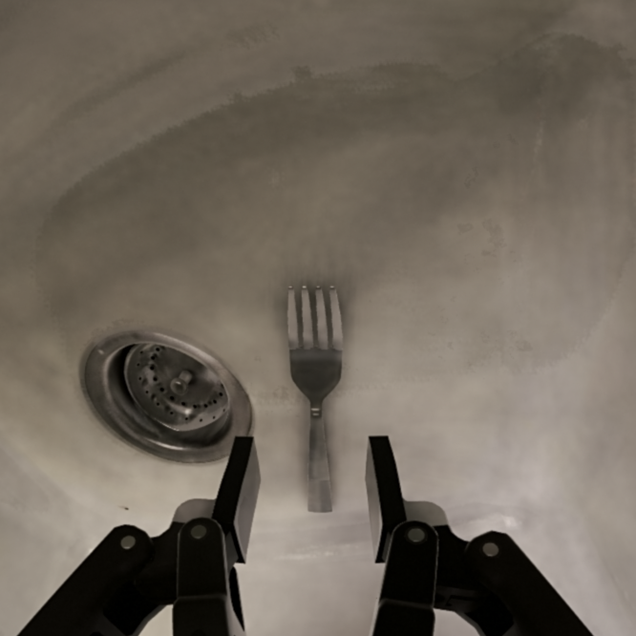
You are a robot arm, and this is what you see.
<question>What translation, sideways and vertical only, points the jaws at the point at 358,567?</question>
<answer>30 millimetres right; 187 millimetres down.</answer>
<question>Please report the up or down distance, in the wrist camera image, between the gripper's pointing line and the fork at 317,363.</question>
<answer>5 millimetres up.</answer>
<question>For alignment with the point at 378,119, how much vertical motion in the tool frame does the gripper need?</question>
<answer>115 millimetres up.</answer>
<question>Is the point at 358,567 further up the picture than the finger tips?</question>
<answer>No.</answer>
